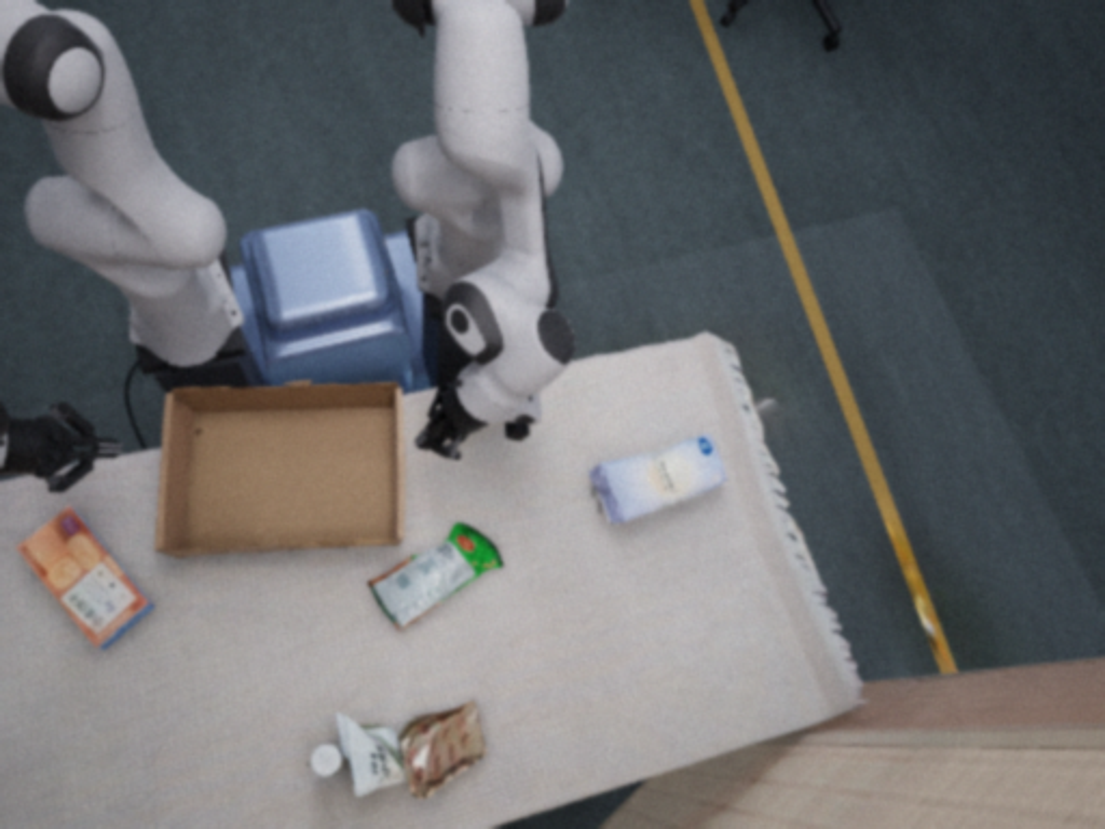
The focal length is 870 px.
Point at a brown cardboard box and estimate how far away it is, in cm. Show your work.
Location: (212, 465)
Opposite edges: (159, 474), (405, 460)
Apparent size = sqrt((405 - 159)**2 + (474 - 460)**2) = 246 px
Physical size ~ 37.3 cm
Distance from the camera = focal length * physical size / apparent size = 870 * 37.3 / 246 = 131.9 cm
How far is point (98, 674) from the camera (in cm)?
131.5
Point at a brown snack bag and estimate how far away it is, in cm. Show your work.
Location: (426, 760)
Opposite edges: (404, 761), (484, 740)
Apparent size = sqrt((484 - 404)**2 + (761 - 740)**2) = 83 px
Physical size ~ 12.9 cm
Distance from the camera = focal length * physical size / apparent size = 870 * 12.9 / 83 = 135.2 cm
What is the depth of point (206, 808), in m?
1.27
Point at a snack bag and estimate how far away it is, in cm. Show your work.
Location: (426, 583)
Opposite edges: (380, 607), (488, 539)
Apparent size = sqrt((488 - 380)**2 + (607 - 539)**2) = 128 px
Physical size ~ 20.7 cm
Distance from the camera = focal length * physical size / apparent size = 870 * 20.7 / 128 = 140.7 cm
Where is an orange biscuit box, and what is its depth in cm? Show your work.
Location: (102, 586)
Opposite edges: (43, 525), (128, 629)
Apparent size = sqrt((128 - 43)**2 + (629 - 525)**2) = 134 px
Physical size ~ 21.0 cm
Distance from the camera = focal length * physical size / apparent size = 870 * 21.0 / 134 = 136.3 cm
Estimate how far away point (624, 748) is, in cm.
138.5
